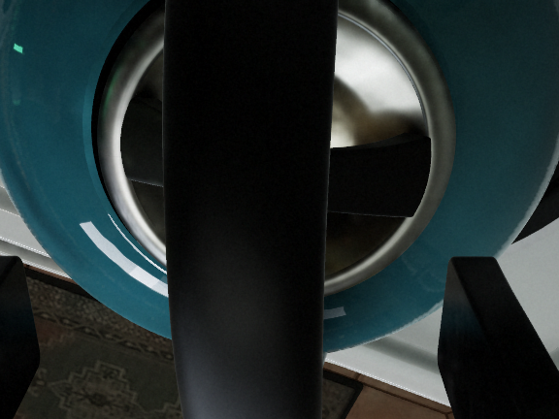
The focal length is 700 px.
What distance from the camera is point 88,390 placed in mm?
1481

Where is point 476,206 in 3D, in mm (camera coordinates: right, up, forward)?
(56, 1, 199)

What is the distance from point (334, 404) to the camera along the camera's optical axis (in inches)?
58.90

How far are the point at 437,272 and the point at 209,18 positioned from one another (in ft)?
0.414

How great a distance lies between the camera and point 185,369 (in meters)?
0.124

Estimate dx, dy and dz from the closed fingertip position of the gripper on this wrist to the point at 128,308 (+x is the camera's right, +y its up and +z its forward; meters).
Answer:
(-0.041, -0.019, 0.103)

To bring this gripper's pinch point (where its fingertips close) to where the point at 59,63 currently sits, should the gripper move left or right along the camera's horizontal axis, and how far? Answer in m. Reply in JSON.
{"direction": "left", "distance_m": 0.051}

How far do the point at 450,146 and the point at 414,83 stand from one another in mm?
20

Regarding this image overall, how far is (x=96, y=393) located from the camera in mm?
1484

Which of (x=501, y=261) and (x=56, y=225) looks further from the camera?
(x=501, y=261)

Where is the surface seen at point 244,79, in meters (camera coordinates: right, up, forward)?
(-0.005, 0.020, 0.107)

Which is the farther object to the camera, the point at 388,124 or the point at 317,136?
the point at 388,124

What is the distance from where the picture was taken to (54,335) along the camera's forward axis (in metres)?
1.422

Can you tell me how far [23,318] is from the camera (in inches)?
4.38

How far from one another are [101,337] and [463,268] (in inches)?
55.03

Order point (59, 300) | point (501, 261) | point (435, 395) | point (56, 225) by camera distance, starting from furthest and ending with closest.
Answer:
1. point (59, 300)
2. point (435, 395)
3. point (501, 261)
4. point (56, 225)

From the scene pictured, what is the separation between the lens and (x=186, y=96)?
0.109 metres

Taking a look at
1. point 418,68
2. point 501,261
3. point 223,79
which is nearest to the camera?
point 223,79

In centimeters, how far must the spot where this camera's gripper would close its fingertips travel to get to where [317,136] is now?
3.0

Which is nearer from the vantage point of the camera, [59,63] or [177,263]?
[177,263]

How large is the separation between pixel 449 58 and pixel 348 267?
0.205 ft

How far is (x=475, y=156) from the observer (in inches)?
7.48

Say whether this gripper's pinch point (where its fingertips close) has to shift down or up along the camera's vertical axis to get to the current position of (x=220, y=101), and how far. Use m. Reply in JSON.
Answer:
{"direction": "up", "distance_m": 0.030}

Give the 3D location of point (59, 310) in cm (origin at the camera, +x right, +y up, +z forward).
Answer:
(-43.9, -20.3, 139.7)

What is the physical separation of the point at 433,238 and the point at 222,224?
0.104m

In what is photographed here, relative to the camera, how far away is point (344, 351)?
1.171ft

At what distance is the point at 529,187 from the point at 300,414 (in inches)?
4.56
